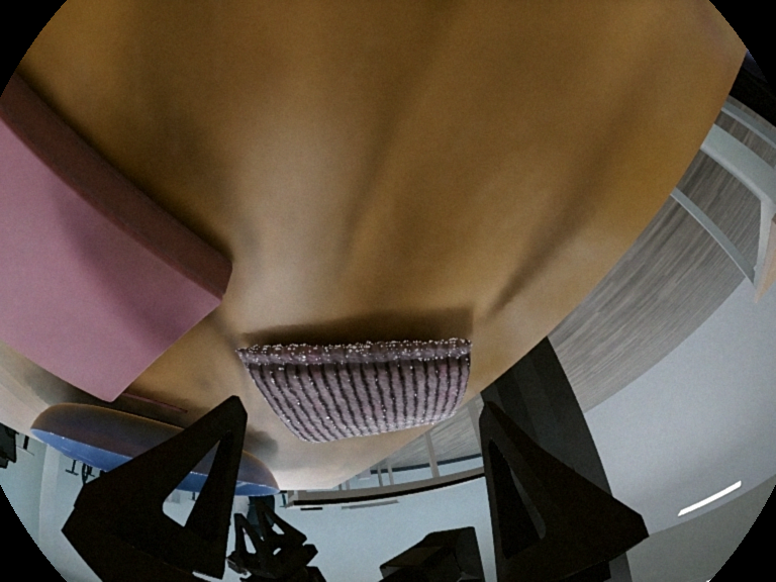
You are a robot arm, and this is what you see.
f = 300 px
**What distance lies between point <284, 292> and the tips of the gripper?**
approx. 5.7 centimeters

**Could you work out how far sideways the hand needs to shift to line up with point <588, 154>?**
right by 7.0 centimeters

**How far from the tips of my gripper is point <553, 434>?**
approx. 38.0 centimeters

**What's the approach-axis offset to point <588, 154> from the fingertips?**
approx. 0.6 centimeters

